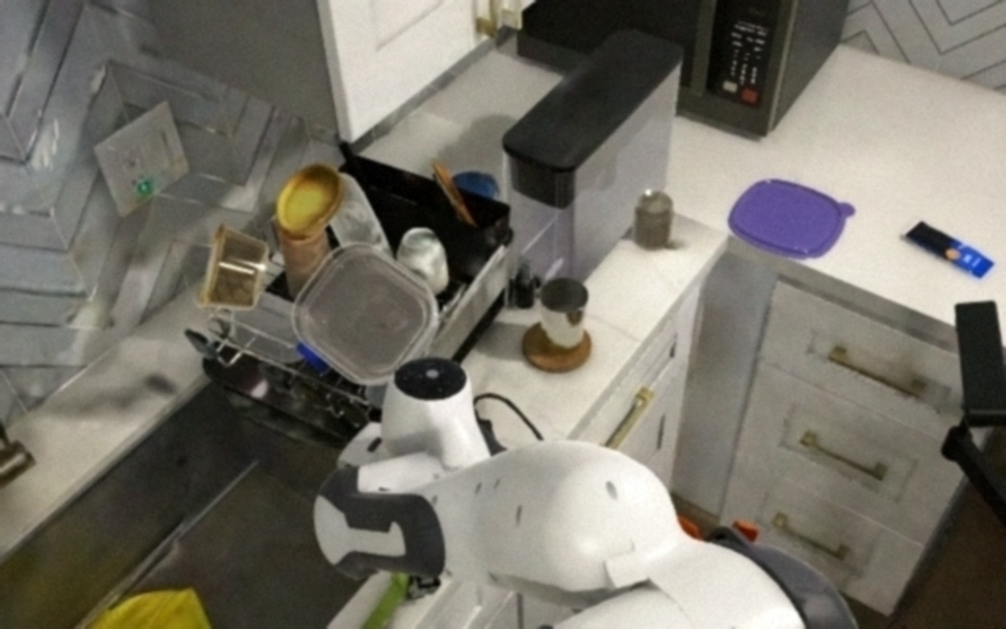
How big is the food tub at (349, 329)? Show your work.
True size ≈ 14.8 cm
Opposite edges: (327, 362), (400, 264)
Size in pixels = √((400 - 327)² + (362 - 264)²) = 122 px
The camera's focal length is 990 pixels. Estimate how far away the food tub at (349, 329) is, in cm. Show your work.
Depth = focal length × true size / size in pixels = 990 × 14.8 / 122 = 120.1 cm
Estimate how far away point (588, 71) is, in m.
1.458
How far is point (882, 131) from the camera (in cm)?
177.0
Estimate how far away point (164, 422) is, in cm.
137.7
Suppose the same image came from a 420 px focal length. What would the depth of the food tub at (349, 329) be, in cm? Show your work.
Depth = focal length × true size / size in pixels = 420 × 14.8 / 122 = 51.0 cm
